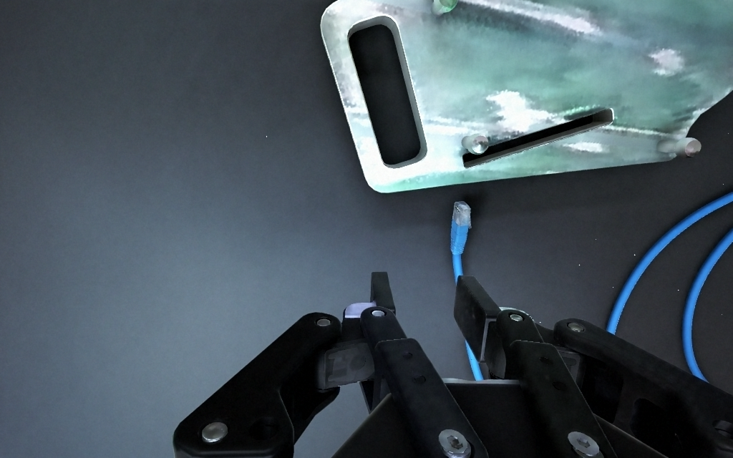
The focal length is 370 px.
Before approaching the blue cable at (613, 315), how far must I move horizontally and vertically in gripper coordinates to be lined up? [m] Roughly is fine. right: 0.18, then down: 0.08
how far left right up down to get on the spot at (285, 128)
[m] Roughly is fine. left: 0.08, then up: 0.07
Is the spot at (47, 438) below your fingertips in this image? yes
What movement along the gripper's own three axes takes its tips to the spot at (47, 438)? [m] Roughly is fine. left: 0.29, then down: 0.18, then forward: 0.10
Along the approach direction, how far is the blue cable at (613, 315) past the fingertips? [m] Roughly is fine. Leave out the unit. 0.11
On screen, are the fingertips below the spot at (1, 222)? yes
